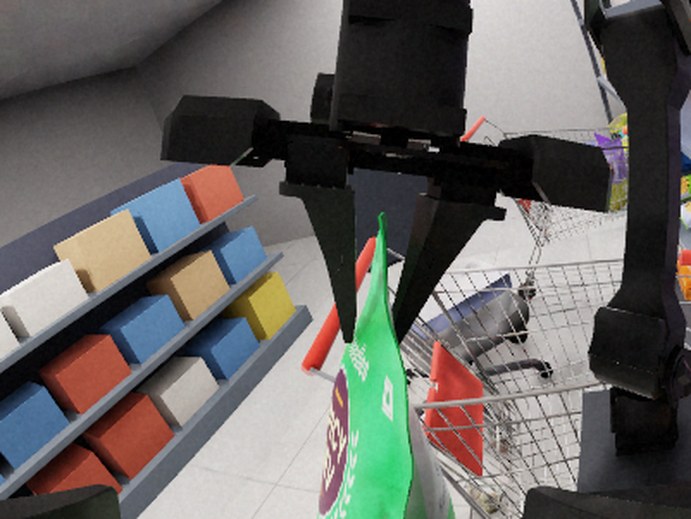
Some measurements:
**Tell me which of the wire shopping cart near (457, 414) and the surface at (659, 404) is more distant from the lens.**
The wire shopping cart near (457, 414)

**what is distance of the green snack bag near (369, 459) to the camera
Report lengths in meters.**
Around 0.136 meters

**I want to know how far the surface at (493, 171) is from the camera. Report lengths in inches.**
Around 7.1 inches

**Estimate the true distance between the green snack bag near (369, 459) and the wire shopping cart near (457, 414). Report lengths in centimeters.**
Around 70.3 centimeters

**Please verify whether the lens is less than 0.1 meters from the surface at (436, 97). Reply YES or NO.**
NO

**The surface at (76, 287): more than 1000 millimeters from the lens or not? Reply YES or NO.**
YES

